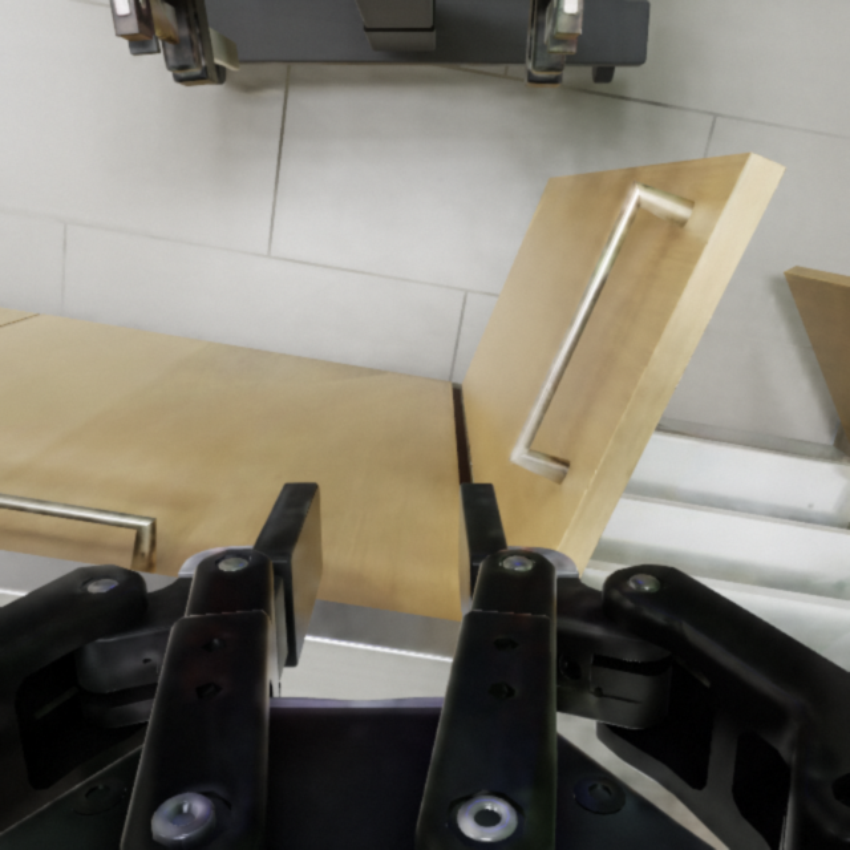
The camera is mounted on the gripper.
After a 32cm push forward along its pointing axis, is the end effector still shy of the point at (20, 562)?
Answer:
No
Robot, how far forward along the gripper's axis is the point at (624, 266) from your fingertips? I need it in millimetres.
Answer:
368mm
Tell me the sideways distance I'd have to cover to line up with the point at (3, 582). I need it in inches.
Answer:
8.1in left
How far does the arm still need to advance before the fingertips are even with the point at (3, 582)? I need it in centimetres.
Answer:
20.7cm
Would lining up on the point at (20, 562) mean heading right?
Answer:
No
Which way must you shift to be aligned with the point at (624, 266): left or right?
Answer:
Right
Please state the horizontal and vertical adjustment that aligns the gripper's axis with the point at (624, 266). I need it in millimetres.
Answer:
137mm right, 20mm up
